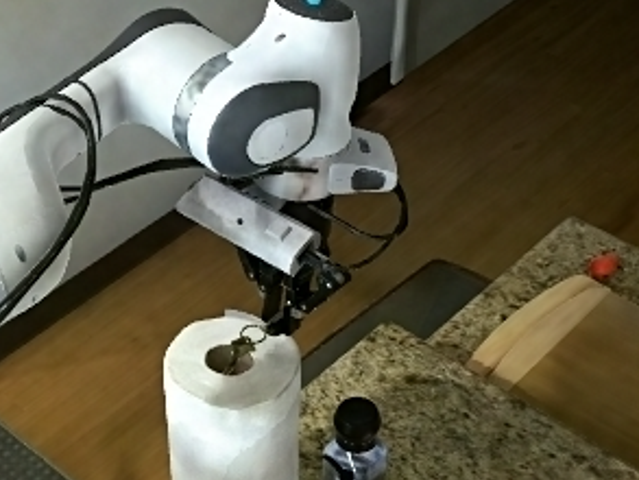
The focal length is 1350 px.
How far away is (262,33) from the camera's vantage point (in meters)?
1.11

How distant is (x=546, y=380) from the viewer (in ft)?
6.06

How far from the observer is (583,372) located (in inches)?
73.27

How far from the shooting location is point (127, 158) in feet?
10.28

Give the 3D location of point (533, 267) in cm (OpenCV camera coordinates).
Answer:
(31.9, 4.1, 206.7)

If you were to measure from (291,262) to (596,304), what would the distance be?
2.992 ft

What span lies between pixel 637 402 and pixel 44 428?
1.52 m

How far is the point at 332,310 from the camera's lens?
322.9cm

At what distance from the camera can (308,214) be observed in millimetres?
1228

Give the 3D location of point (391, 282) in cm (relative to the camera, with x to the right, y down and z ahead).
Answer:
(17.3, 10.4, 330.8)

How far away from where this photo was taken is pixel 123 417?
296.0 centimetres

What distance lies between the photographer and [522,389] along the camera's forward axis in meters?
1.83

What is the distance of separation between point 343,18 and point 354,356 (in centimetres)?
71.9

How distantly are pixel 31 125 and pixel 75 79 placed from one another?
0.07 metres

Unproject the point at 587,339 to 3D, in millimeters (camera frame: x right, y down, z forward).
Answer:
(370, 138, 1908)

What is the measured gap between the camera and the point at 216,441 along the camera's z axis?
53.01 inches

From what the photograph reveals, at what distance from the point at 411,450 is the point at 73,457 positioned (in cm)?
140.1

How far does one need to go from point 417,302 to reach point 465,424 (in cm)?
62.0
